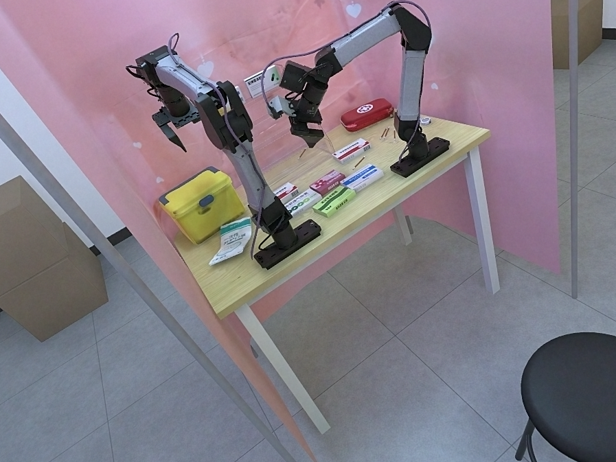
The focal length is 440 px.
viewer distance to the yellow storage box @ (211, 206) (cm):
144
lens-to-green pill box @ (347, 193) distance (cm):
134
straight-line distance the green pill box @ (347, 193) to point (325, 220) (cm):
11
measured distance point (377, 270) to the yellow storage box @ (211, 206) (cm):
99
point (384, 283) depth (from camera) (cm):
206
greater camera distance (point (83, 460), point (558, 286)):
point (83, 460)
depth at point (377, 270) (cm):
214
